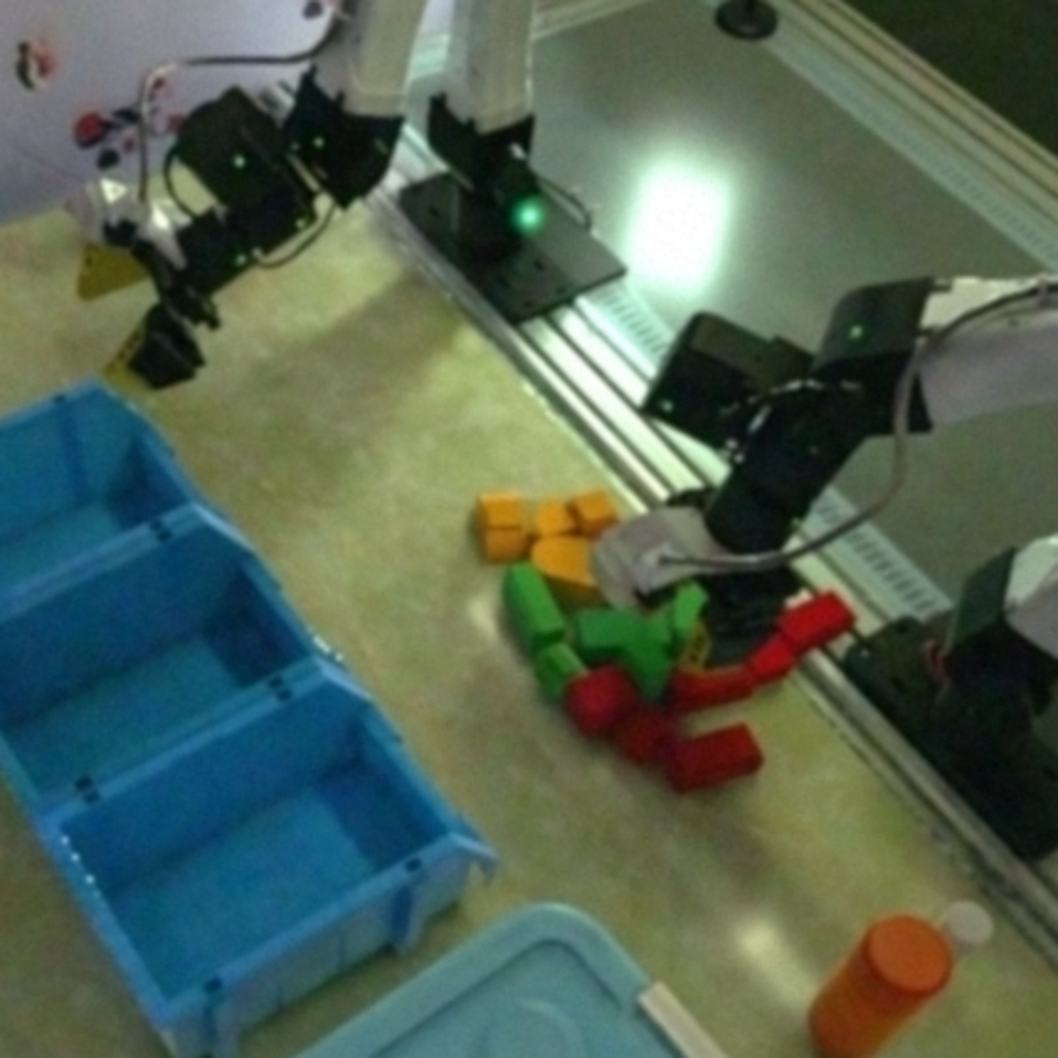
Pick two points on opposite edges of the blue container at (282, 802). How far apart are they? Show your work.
Real size: about 17.4 cm
Opposite edges: (197, 735), (343, 968)
Size in pixels = sqrt((343 - 197)^2 + (968 - 735)^2) = 275 px
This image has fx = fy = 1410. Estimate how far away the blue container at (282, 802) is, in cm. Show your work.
Depth = focal length * real size / size in pixels = 1410 * 17.4 / 275 = 89.2 cm
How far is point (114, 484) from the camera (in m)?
1.098
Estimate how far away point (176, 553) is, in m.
0.955
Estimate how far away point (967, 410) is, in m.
0.760
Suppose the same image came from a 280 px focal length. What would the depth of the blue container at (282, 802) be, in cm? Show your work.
Depth = focal length * real size / size in pixels = 280 * 17.4 / 275 = 17.7 cm
